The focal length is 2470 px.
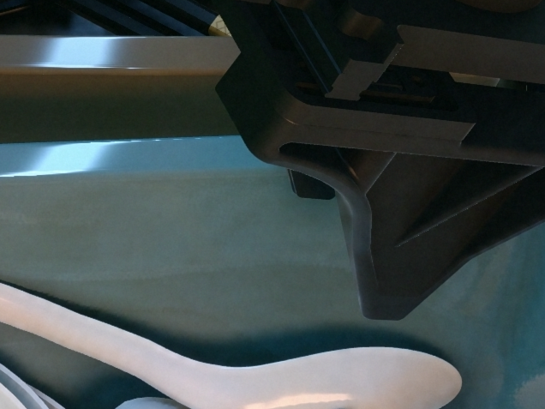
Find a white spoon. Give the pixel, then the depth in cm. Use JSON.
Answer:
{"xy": [259, 388], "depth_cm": 67.7}

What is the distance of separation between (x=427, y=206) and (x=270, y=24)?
0.078m

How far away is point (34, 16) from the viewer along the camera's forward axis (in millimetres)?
813

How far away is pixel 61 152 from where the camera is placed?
2.188 feet

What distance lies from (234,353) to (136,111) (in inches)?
3.19

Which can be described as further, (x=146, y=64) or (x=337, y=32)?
(x=146, y=64)

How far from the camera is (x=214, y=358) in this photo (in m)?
0.706

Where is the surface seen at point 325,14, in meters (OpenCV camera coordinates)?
(0.010, -0.037, 0.478)

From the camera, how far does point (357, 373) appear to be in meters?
0.680

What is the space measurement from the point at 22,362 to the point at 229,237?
0.075 metres

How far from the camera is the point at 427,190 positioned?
0.548 meters

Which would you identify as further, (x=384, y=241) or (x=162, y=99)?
(x=162, y=99)

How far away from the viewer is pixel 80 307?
692mm

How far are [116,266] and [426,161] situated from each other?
166 millimetres

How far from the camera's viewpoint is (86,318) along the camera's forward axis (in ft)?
2.237

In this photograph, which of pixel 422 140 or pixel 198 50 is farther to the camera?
pixel 198 50

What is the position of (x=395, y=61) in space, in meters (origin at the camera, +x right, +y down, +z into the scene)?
(0.024, -0.028, 0.487)

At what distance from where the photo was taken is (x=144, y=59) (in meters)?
0.686
